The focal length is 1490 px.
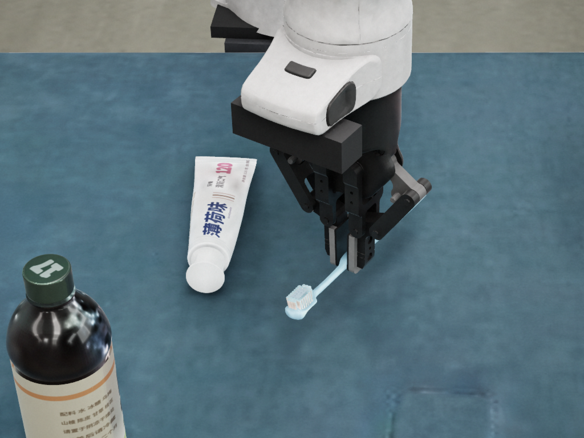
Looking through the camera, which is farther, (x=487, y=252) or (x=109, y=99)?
(x=109, y=99)

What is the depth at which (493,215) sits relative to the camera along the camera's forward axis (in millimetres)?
1270

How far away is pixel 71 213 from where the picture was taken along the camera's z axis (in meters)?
1.290

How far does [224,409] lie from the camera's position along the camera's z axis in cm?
109.3

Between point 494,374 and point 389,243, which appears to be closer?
point 494,374

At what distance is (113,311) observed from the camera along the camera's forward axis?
118.6cm

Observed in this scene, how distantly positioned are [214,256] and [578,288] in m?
0.292

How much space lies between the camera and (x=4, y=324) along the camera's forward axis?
3.861 ft

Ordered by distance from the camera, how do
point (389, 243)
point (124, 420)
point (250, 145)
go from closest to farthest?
point (124, 420) < point (389, 243) < point (250, 145)

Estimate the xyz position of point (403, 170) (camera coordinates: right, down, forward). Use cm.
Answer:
(8.0, -3.5, 106.6)

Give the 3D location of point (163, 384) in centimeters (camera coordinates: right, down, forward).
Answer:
(-9.6, 12.4, 111.7)

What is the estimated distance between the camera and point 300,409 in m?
1.091

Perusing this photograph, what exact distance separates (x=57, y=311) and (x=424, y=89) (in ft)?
1.977

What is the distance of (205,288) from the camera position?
119.2cm

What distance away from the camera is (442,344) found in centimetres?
114.2

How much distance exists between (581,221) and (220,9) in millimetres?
482

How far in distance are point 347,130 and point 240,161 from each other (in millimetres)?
356
